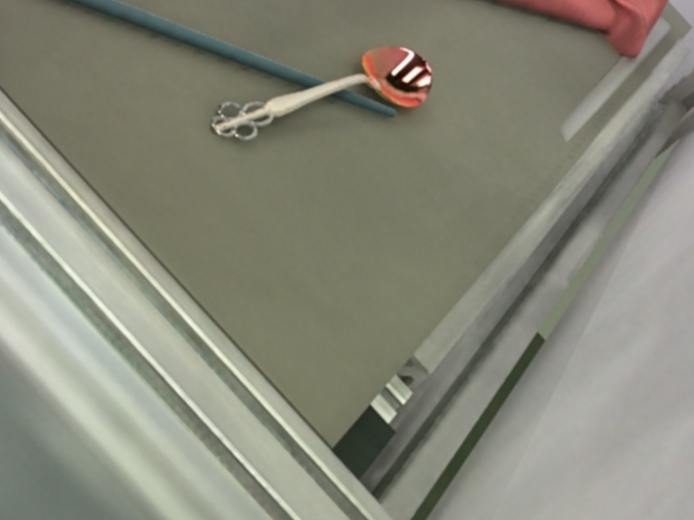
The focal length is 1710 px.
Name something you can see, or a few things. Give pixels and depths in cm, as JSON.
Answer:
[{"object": "metallic spoon", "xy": [408, 79], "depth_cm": 76.0}]

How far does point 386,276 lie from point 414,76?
0.145 meters

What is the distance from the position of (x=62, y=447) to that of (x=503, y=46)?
0.494 metres

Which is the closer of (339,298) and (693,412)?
(693,412)

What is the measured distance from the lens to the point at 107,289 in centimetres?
51.5

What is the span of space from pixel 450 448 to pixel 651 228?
288 millimetres

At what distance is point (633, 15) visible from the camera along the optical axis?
1013mm

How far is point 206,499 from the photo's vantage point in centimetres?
48.2

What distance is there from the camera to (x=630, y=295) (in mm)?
780

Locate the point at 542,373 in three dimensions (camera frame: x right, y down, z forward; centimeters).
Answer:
(9.0, 5.2, 78.7)

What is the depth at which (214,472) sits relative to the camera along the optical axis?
492 millimetres

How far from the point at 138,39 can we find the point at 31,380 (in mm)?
202

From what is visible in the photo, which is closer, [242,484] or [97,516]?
[97,516]

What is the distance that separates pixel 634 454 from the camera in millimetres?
509

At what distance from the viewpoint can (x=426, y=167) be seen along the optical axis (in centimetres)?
73.3

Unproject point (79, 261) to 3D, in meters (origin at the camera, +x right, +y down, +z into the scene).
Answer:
(-0.080, 0.000, 0.514)

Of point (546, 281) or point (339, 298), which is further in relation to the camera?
point (546, 281)

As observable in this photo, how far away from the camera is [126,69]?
0.609 m
